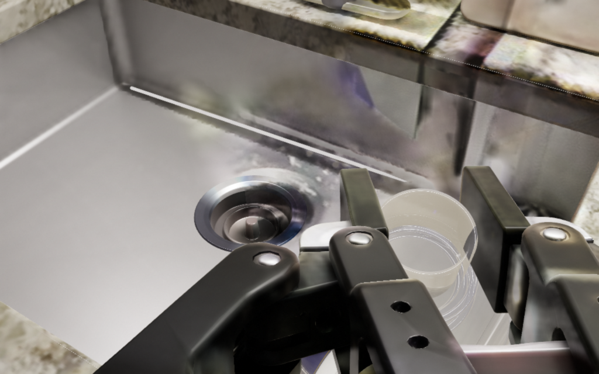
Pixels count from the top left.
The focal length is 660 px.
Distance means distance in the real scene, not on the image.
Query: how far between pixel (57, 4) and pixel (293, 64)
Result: 26.5 centimeters
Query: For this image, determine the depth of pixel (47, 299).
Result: 59.1 centimeters
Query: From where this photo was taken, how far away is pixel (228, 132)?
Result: 77.4 centimeters
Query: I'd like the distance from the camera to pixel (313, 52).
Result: 66.2 centimeters
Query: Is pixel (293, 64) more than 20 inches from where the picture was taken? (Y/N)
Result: Y
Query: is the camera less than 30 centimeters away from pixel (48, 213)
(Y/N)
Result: N
